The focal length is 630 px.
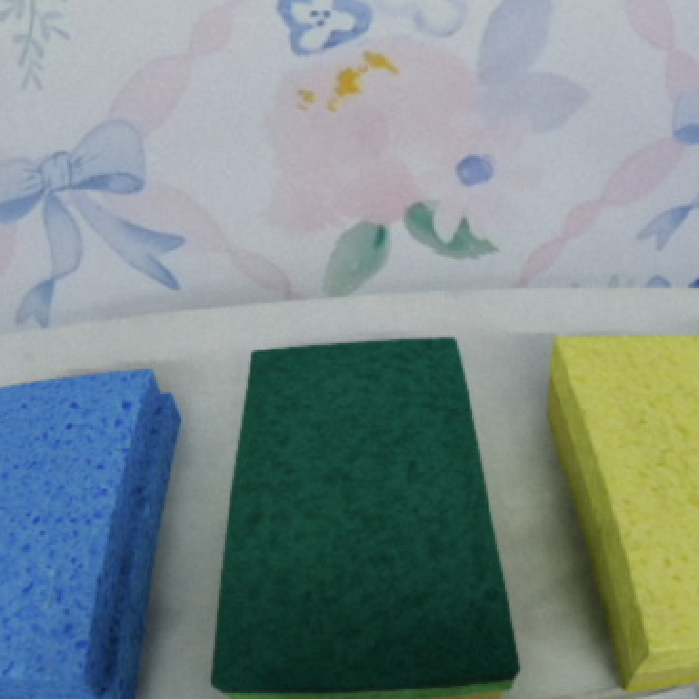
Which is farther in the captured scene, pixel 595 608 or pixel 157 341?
pixel 157 341

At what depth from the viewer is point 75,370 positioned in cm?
27.5

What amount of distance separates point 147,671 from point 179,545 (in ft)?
0.149

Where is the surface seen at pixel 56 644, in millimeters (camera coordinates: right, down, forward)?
(-79, 73, 140)

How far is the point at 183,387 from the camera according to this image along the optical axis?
0.849 feet

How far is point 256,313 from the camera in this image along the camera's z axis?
296 mm

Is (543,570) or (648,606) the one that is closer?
(648,606)

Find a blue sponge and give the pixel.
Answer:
(21, 595)

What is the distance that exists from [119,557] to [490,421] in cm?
14.0

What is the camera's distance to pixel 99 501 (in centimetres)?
17.6

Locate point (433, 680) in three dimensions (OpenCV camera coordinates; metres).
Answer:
(0.017, 0.071, 0.121)

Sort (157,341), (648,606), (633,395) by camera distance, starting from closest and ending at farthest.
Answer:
1. (648,606)
2. (633,395)
3. (157,341)

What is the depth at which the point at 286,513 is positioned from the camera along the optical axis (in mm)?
158

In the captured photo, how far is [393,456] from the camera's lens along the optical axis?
0.171 metres

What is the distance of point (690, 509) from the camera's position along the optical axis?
0.499 ft

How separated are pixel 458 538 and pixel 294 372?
3.11 inches

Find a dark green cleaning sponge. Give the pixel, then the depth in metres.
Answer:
[347,559], 0.146 metres

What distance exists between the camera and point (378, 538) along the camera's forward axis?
15.0 centimetres

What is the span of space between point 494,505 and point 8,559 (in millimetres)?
156
